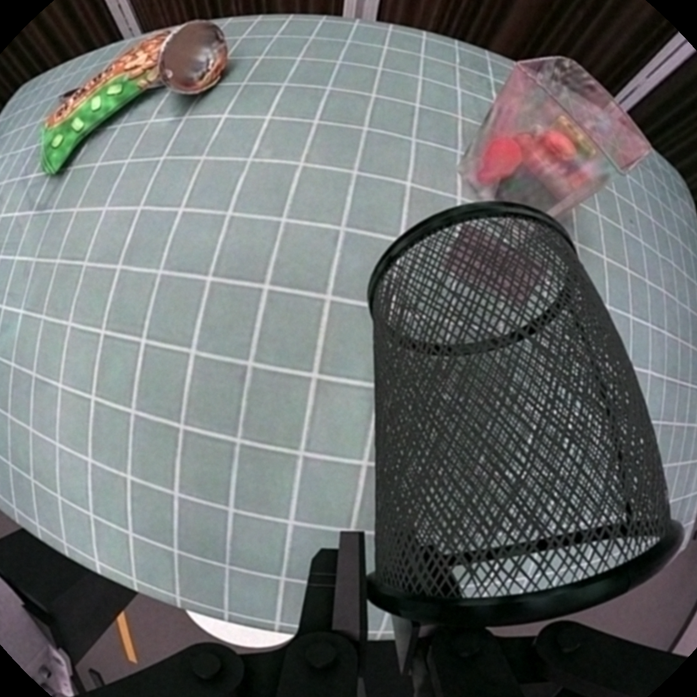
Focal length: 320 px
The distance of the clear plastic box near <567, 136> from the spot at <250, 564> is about 12.5 inches.
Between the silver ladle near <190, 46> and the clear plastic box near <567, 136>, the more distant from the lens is the silver ladle.
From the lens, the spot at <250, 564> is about 6.7 inches away.
